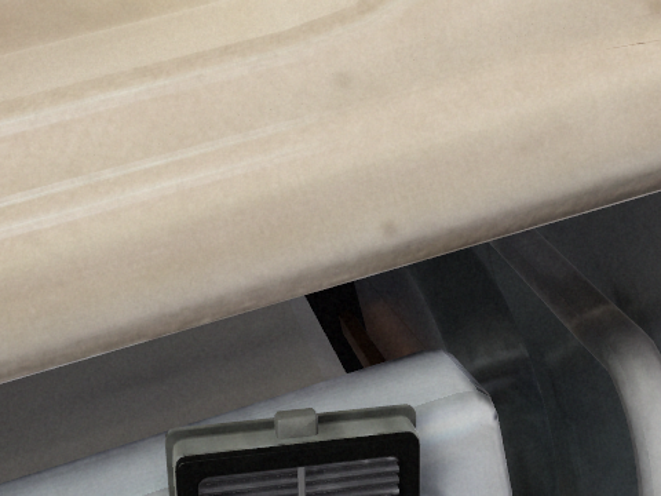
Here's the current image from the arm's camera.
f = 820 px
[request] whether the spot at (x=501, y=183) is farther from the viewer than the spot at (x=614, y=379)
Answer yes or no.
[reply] No
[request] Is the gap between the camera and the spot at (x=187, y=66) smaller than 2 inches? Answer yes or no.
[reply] No
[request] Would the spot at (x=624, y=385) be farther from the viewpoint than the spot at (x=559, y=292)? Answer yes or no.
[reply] No
